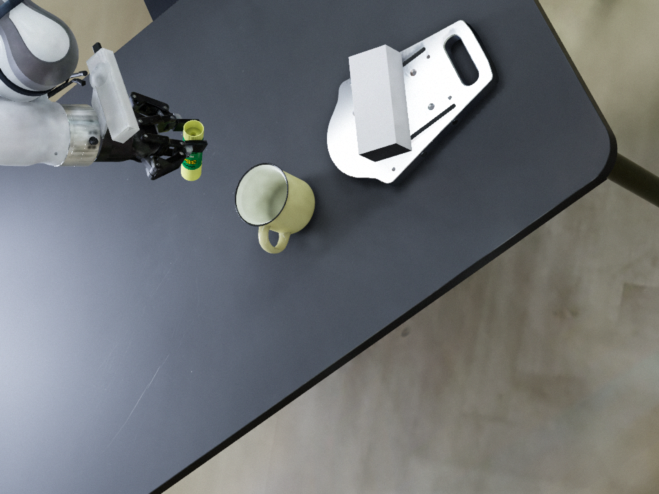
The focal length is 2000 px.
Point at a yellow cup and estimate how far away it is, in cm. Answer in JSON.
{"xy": [284, 195], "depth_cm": 300.9}
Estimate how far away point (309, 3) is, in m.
3.070
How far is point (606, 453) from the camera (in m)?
3.448
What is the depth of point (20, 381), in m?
3.231
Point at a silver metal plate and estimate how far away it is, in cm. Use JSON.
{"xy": [431, 114], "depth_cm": 288.1}
